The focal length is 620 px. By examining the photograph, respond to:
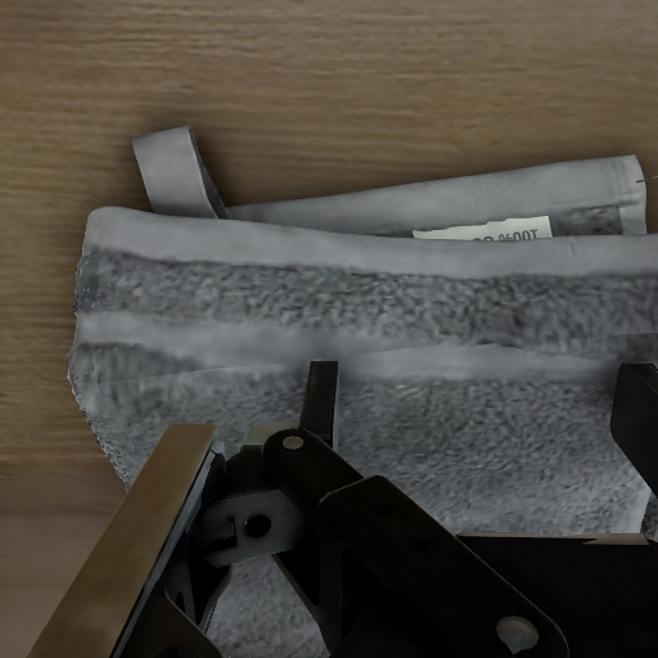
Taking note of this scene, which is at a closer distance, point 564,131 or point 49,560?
point 564,131

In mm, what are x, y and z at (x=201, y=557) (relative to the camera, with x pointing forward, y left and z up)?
(116, 24, -43)

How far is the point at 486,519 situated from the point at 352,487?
0.125 meters

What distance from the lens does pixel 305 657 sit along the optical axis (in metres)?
0.223

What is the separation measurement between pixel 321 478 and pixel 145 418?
0.266 feet

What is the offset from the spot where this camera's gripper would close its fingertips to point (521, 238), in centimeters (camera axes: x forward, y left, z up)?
(0.2, -1.5, 3.9)

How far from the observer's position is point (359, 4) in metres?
0.170

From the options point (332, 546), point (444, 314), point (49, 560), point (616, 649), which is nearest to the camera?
point (616, 649)

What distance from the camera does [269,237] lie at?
169mm

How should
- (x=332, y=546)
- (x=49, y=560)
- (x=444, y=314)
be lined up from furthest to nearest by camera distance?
1. (x=49, y=560)
2. (x=444, y=314)
3. (x=332, y=546)

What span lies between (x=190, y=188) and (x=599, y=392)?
0.124 meters

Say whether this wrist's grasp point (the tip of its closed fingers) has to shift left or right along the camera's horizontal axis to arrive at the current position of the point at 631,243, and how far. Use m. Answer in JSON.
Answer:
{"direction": "right", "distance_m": 0.039}

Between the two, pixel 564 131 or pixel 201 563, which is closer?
pixel 201 563

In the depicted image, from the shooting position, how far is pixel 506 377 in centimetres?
17.0

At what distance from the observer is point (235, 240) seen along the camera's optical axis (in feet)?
0.552

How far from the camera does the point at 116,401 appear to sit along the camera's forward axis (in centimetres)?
17.0

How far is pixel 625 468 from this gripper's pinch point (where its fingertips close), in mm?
61

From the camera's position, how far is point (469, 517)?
0.207m

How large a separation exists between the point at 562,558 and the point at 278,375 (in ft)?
0.298

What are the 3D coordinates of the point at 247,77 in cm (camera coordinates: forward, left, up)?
(17.8, 2.3, 7.2)

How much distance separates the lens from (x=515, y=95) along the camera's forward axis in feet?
0.574

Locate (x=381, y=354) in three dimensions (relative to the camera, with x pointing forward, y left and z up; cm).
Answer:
(16.5, -1.4, -0.7)

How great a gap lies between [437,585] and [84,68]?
169mm

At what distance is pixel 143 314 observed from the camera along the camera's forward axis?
0.558 ft

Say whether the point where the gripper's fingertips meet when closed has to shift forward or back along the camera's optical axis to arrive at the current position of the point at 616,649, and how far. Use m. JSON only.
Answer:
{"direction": "back", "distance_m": 0.094}

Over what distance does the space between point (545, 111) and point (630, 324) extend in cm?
6.5

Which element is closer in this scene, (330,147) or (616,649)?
(616,649)
